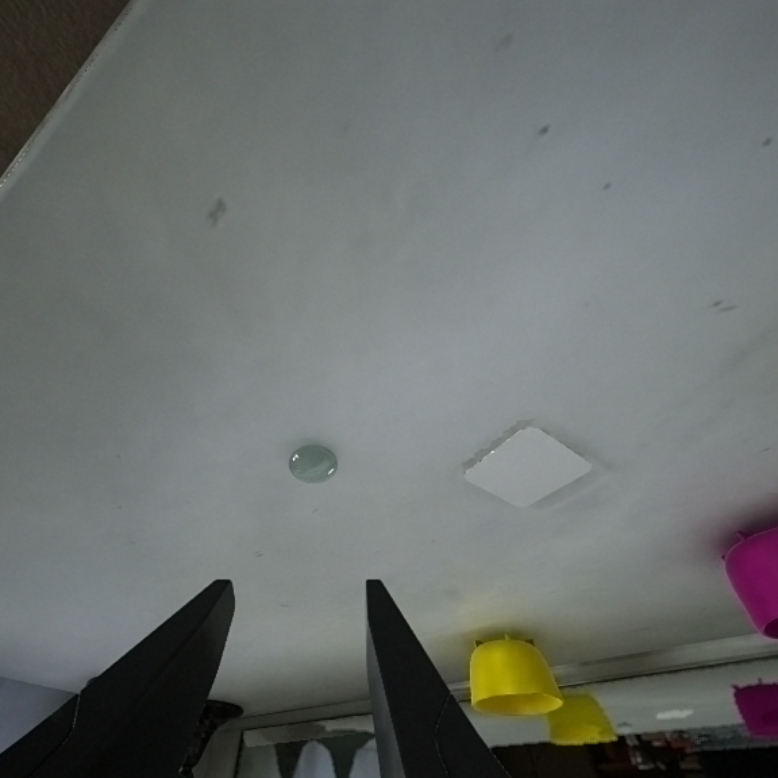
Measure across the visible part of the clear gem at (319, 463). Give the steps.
Real size: about 1.8 cm
Opposite edges: (289, 463), (337, 463)
Size in the image = 337 - 289 = 48 px
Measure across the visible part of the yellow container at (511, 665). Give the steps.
Real size: about 5.3 cm
Opposite edges: (470, 677), (550, 671)
Size in the image = sqrt((550 - 470)^2 + (677 - 671)^2) = 80 px
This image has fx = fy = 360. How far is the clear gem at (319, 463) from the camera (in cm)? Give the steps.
Depth = focal length * real size / size in the image = 360 * 1.8 / 48 = 13.5 cm
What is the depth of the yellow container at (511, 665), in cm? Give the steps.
Depth = focal length * real size / size in the image = 360 * 5.3 / 80 = 23.9 cm
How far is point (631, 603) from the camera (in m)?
0.224
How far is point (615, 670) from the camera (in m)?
0.287
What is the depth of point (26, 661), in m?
0.299
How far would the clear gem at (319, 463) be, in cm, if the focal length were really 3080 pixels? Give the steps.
Depth = focal length * real size / size in the image = 3080 * 1.8 / 48 = 115.5 cm
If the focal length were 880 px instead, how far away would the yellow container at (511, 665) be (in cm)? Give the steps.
Depth = focal length * real size / size in the image = 880 * 5.3 / 80 = 58.3 cm
